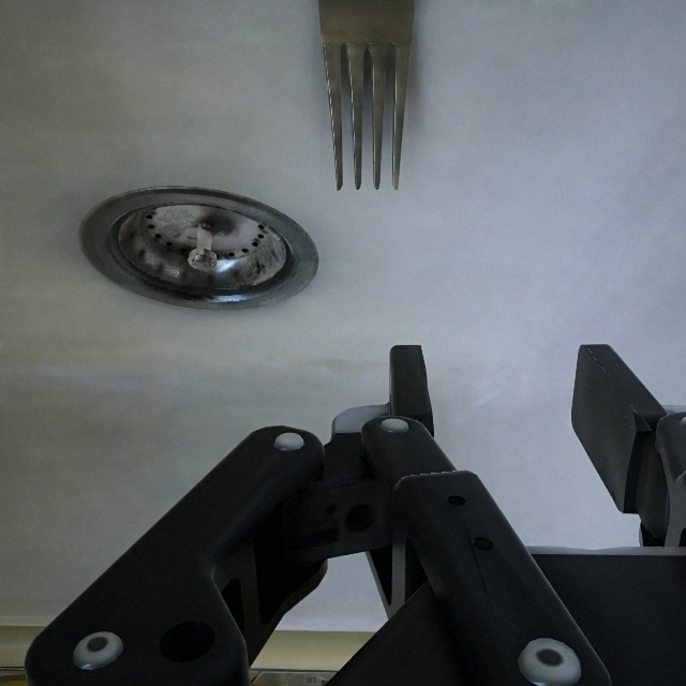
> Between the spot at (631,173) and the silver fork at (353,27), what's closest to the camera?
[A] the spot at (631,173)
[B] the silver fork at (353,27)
[B] the silver fork at (353,27)
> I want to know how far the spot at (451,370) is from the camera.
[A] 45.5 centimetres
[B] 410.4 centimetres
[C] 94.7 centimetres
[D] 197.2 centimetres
[A] 45.5 centimetres
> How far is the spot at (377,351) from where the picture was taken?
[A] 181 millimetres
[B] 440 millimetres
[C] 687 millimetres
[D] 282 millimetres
[B] 440 millimetres
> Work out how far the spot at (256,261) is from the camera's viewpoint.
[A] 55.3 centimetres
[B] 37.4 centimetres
[B] 37.4 centimetres
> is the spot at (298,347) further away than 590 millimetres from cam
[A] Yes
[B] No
[B] No
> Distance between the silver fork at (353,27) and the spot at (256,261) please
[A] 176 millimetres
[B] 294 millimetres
[A] 176 millimetres
